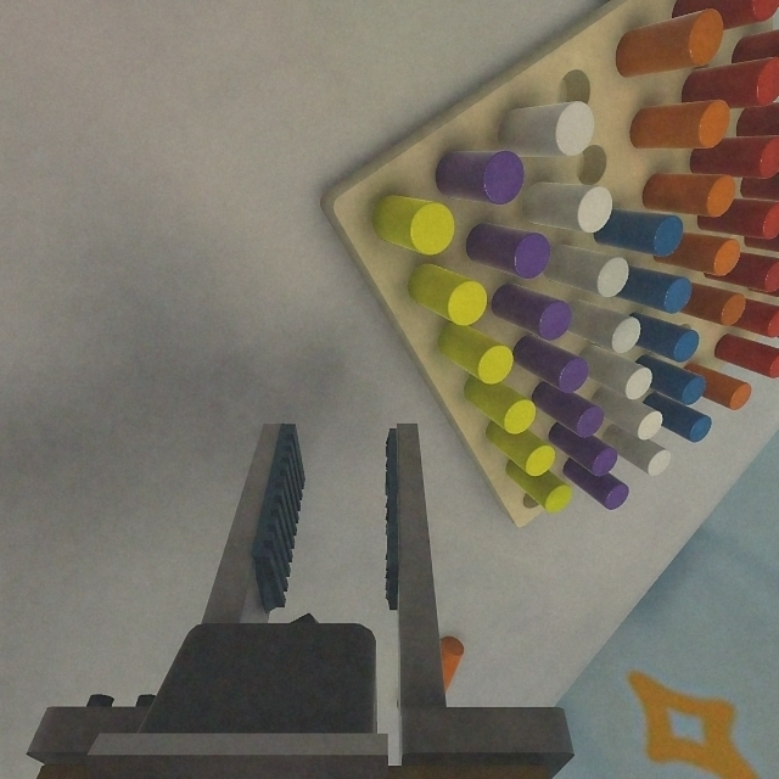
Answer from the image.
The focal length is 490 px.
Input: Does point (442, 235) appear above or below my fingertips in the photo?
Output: Above.
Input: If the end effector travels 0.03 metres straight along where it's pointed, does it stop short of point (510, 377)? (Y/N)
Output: Y.
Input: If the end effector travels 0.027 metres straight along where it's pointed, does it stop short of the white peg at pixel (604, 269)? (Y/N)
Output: Y.
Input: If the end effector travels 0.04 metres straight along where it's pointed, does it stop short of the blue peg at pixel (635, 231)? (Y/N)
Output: Y.
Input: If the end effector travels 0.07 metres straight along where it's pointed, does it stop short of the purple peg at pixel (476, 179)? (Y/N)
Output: N.
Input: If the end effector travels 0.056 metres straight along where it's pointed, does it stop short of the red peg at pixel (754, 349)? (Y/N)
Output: Y.
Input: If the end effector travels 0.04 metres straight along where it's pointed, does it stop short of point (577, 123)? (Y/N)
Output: Y.
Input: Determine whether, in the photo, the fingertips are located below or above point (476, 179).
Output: Below.
